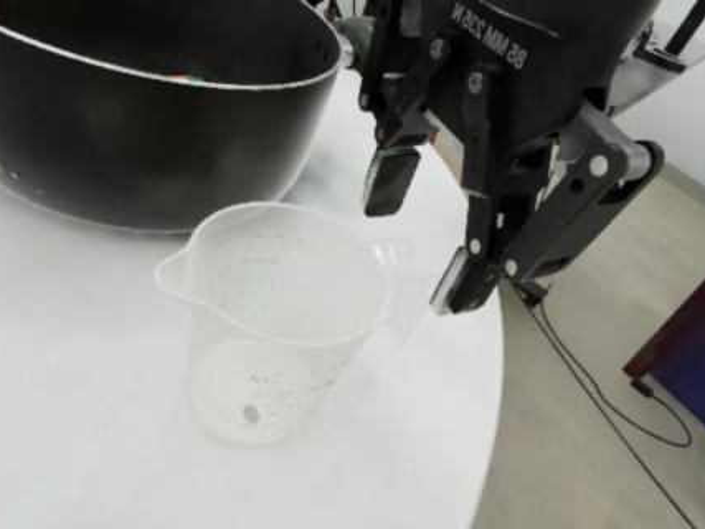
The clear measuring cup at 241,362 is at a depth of 7.7 inches.
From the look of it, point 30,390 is 9.2 inches from the camera.
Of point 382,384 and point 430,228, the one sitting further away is point 430,228.
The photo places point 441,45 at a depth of 7.3 inches.
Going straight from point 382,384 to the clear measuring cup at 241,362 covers 4.7 inches.
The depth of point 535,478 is 46.4 inches.
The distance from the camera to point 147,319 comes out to 11.0 inches.
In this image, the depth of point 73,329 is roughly 10.3 inches.
